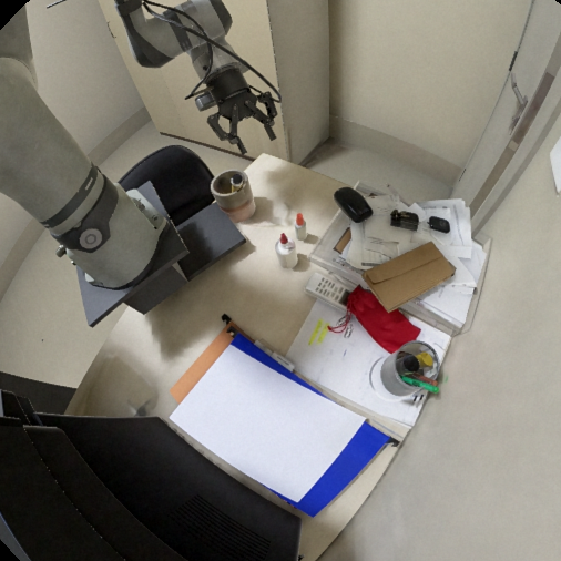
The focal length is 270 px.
- the orange folder at x=187, y=386 vs the point at x=320, y=84 nearer: the orange folder at x=187, y=386
- the black computer mouse at x=352, y=197 z distance from camera: 57cm
- depth of the clear plastic letter tray at x=342, y=222: 59cm
- dist the blue folder at x=338, y=478 to the point at x=271, y=110: 72cm
